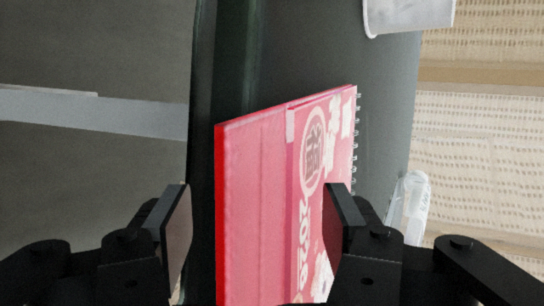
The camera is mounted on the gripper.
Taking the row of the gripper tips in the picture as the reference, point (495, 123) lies above it.
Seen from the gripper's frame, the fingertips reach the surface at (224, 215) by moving 1 cm left, 1 cm down and 3 cm forward.
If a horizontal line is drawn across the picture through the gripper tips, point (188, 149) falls above it.
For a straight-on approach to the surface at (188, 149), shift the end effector 3 cm left and 1 cm up.
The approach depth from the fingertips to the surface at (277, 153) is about 8 cm.
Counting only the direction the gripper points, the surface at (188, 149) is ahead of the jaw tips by 6 cm.
